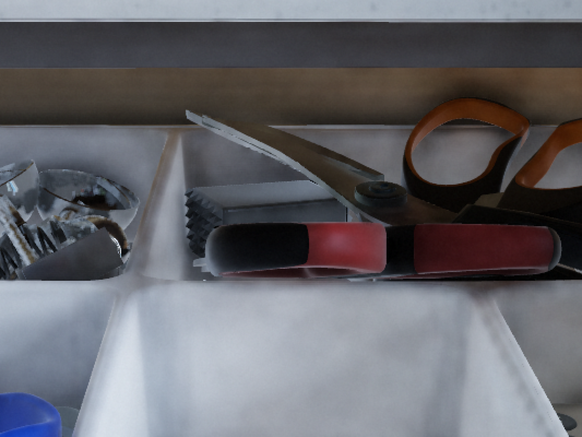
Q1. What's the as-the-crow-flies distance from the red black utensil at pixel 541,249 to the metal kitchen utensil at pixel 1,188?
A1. 25.0 cm.

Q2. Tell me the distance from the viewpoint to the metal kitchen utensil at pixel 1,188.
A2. 54.4 cm.

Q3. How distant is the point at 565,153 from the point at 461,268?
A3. 25.2 cm.

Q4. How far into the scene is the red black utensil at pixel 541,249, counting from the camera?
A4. 36.3 cm.

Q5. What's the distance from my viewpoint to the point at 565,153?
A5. 60.7 cm.

